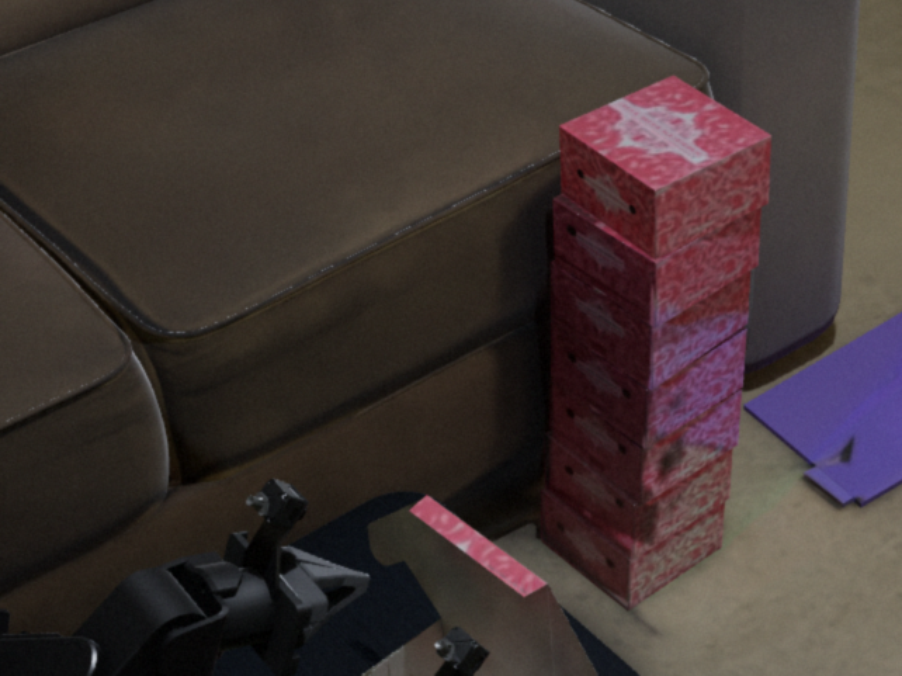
Q1. Tell me how far into the scene the patterned box located at (706, 179) sits, measured from the camera. No need to be exact. Tell me briefly.
A1. In camera coordinates, the patterned box located at (706, 179) has a depth of 1.9 m.

Q2. the patterned box located at (706, 179) how wide
No need to be exact. Tell me briefly.
A2. The span of the patterned box located at (706, 179) from edge to edge is 0.2 m.

